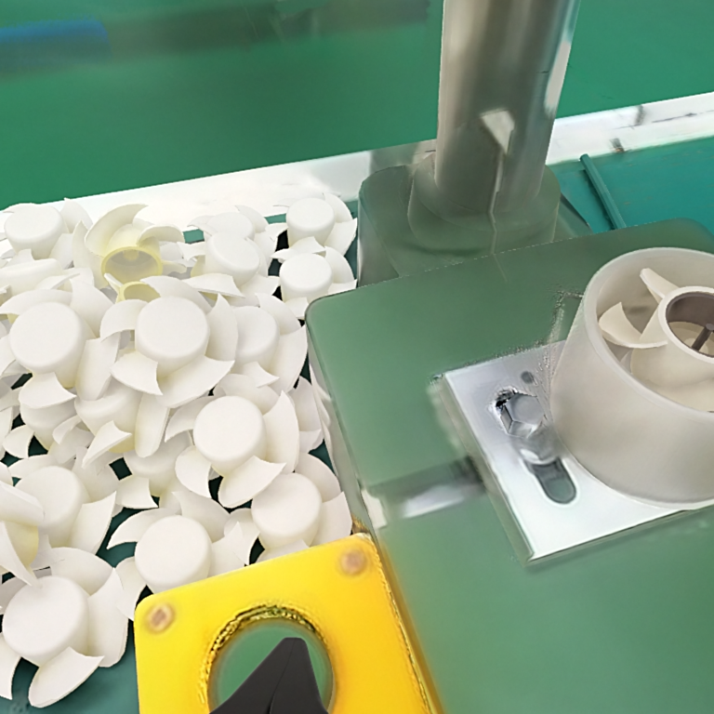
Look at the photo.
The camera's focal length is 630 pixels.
[request] For a straight-on approach to the heaped impeller located at (247, 439), what lateral and vertical repositioning does the gripper need first?
[reply] left 2.3 centimetres, then up 1.8 centimetres
[request] Estimate how much forward motion is left before the fingertips come level with the heaped impeller located at (247, 439).
[reply] 8.5 centimetres
[request] Specify the displacement of the fingertips to pixel (287, 404), resolved along the gripper's left-right, up-down and forward-back axes.
[reply] left 1.1 centimetres, then up 2.5 centimetres, then forward 9.8 centimetres
[request] How far is the fingertip position from pixel (278, 579)?
[reply] 3.9 centimetres
